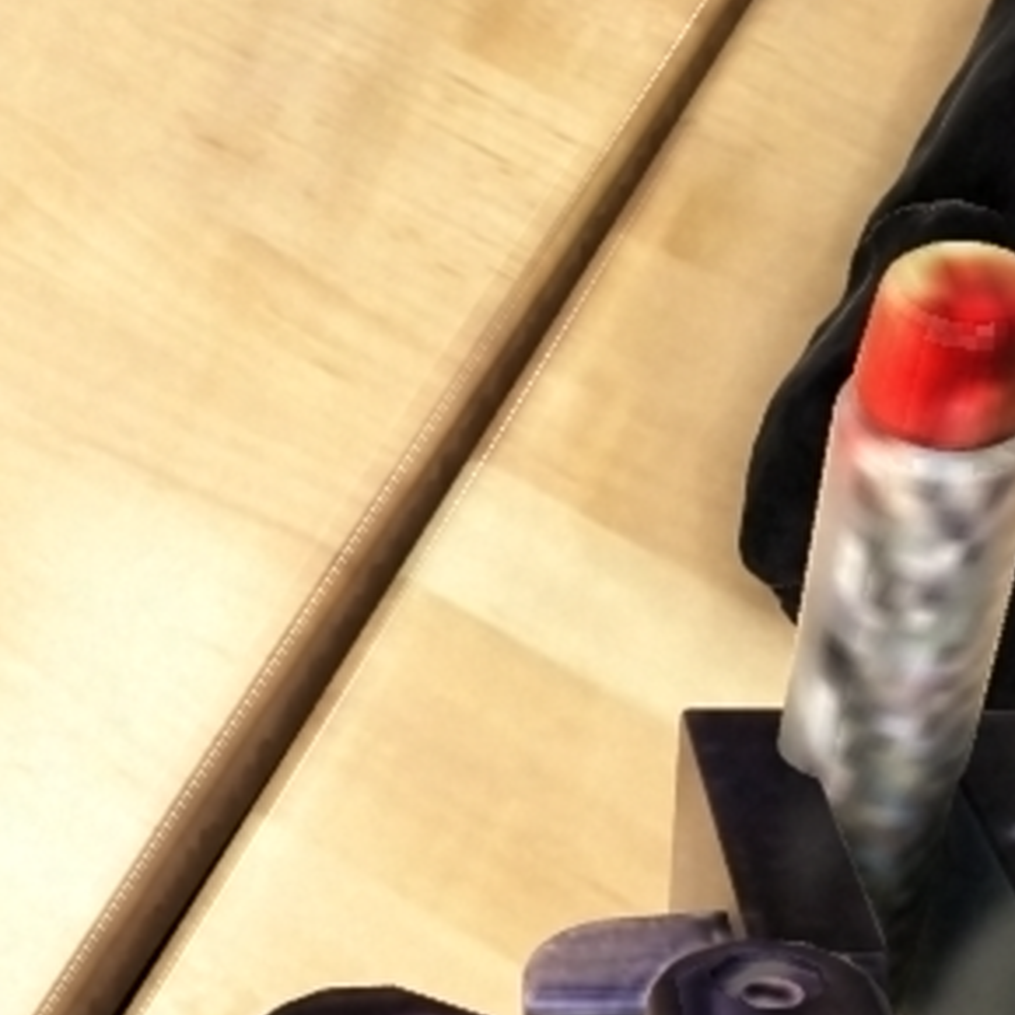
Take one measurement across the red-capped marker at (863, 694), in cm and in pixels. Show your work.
Physical size ≈ 1.1 cm
Edges: (788, 677), (975, 721)
Apparent size = √((975 − 788)² + (721 − 677)²) = 192 px
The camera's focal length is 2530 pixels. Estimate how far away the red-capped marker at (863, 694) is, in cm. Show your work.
Distance from the camera = focal length × physical size / apparent size = 2530 × 1.1 / 192 = 14.5 cm
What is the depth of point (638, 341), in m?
0.477
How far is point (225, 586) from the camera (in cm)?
47.6
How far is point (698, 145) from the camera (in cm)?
48.3
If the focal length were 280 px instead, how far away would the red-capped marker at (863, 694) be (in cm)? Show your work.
Distance from the camera = focal length × physical size / apparent size = 280 × 1.1 / 192 = 1.6 cm
